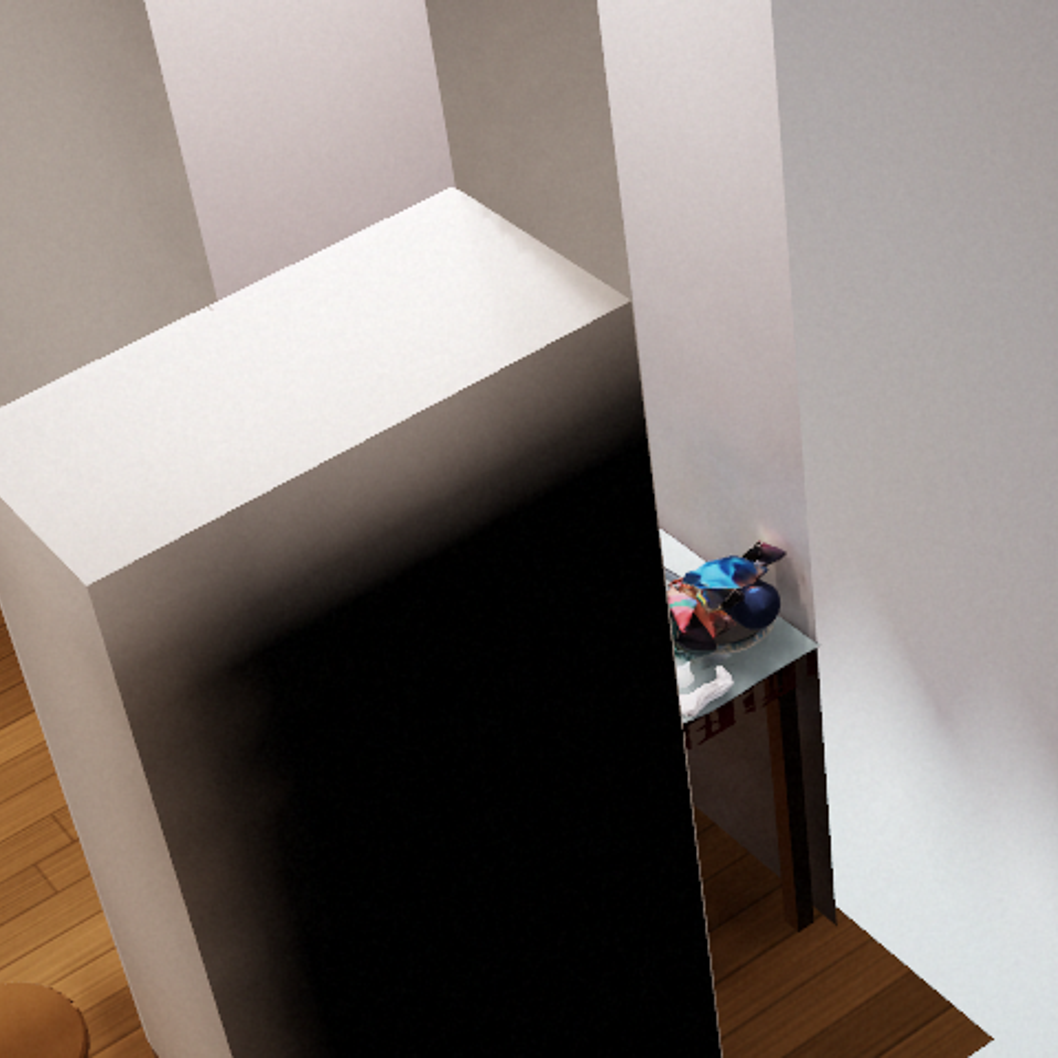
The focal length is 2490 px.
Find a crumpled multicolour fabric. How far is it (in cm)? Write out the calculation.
Pixel: (704, 585)
Endpoints: (712, 559), (743, 625)
Size in pixels = sqrt((743 - 712)**2 + (625 - 559)**2) = 73 px
Physical size ~ 12.8 cm
Depth = focal length * physical size / size in pixels = 2490 * 12.8 / 73 = 436.6 cm
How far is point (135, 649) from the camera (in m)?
2.974
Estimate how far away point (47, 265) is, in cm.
510.1
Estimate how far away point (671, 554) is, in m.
4.634
